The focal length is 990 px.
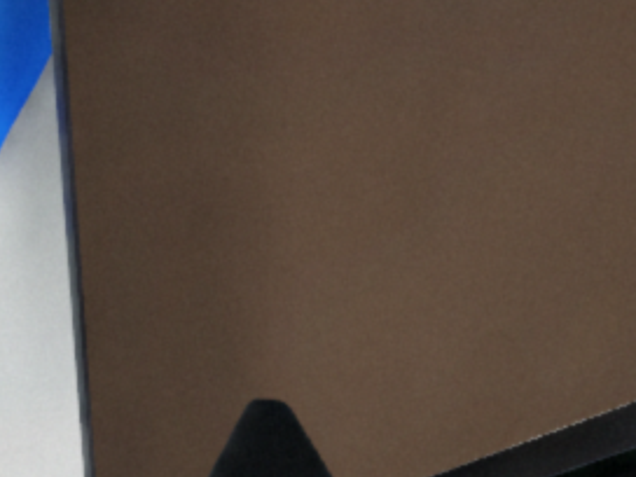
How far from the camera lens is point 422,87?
0.21 metres

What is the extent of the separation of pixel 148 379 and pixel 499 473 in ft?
0.42

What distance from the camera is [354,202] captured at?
0.21 meters

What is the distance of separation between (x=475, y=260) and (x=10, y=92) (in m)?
0.15

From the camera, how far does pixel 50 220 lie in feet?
1.08

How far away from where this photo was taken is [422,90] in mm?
208

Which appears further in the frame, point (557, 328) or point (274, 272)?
point (557, 328)

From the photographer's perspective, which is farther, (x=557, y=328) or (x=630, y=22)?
(x=557, y=328)

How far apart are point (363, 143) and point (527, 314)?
77 millimetres

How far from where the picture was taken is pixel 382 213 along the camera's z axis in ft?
0.71

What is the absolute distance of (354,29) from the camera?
0.19 meters

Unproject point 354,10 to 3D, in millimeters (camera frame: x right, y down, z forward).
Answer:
(7, -44, 190)

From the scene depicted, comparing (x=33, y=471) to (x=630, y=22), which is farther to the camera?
(x=33, y=471)

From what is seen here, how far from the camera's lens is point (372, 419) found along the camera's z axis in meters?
0.24

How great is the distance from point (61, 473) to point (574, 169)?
23.5 cm

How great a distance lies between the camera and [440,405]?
0.835ft

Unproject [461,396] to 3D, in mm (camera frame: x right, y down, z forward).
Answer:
(36, 40, 257)
